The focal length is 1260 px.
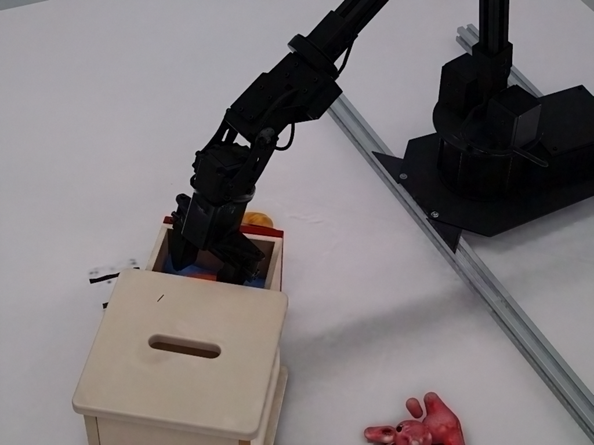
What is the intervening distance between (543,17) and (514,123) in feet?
1.38

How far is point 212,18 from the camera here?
1.57 meters

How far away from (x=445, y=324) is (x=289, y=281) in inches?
6.28

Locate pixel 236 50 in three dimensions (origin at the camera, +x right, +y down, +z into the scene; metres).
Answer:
(-0.073, -0.207, 1.523)

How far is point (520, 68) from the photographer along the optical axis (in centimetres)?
151.3

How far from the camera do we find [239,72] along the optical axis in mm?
1493

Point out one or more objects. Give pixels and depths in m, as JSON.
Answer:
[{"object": "pink rabbit", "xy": [438, 419], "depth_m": 1.103}]

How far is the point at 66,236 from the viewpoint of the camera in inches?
50.74

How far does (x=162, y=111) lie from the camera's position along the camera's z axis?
4.713ft

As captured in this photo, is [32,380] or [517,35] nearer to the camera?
[32,380]

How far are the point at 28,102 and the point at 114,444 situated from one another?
54.0cm

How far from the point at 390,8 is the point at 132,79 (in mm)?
348

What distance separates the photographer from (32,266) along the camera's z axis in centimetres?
125.7

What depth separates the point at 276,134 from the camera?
1042 mm

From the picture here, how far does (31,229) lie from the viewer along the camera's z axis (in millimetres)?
1295

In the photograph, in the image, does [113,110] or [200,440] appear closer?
[200,440]

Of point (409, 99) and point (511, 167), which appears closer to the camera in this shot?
point (511, 167)

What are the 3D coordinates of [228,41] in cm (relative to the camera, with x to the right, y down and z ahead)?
(-8.4, -22.1, 153.6)
